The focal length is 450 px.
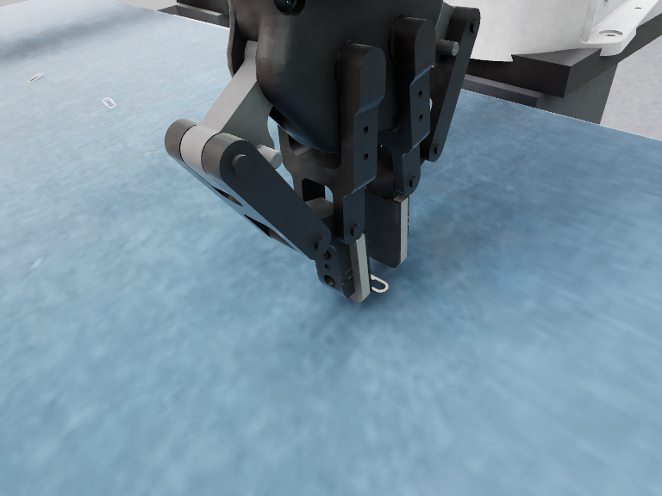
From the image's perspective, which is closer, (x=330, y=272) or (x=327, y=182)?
(x=327, y=182)

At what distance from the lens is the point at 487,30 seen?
1.172 ft

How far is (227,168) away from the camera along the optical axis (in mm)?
110

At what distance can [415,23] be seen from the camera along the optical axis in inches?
5.37

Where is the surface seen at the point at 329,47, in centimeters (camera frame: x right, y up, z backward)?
(0.0, 5.4, -12.2)

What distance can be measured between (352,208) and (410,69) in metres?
0.05

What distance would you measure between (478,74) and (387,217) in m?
0.26

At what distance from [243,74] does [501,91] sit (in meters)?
0.31

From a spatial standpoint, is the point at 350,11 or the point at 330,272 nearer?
the point at 350,11

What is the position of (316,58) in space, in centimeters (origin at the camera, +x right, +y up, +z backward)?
(-0.4, 5.0, -12.0)

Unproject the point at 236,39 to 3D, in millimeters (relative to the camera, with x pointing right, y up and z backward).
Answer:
(-25, 54, -118)

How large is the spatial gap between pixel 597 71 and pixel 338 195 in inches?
12.63

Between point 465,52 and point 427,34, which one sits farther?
point 465,52

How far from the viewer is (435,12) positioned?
153 millimetres

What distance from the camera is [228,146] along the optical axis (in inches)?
4.25

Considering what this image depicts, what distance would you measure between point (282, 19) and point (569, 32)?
32.5 centimetres

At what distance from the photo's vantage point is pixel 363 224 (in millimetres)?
168

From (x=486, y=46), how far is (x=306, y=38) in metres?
0.30

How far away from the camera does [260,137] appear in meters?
0.12

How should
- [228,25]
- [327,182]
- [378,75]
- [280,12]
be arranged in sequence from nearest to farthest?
[280,12] → [378,75] → [327,182] → [228,25]

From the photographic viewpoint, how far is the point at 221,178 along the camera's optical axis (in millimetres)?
110

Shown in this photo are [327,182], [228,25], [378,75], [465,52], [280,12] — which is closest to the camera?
[280,12]

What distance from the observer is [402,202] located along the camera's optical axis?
18.7 centimetres
